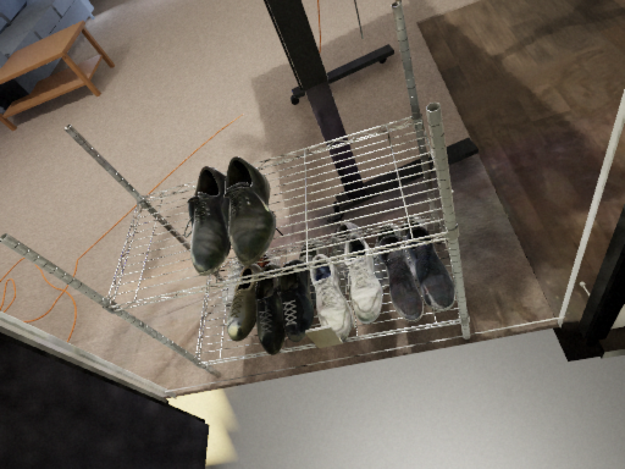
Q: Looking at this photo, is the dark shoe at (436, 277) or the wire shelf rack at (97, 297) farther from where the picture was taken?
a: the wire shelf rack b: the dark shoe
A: b
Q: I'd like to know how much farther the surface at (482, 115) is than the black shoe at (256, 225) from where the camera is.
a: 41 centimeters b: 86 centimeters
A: b
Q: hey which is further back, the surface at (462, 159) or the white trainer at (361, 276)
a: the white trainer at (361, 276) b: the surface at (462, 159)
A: b
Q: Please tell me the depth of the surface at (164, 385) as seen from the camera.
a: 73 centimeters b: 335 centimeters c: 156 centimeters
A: c
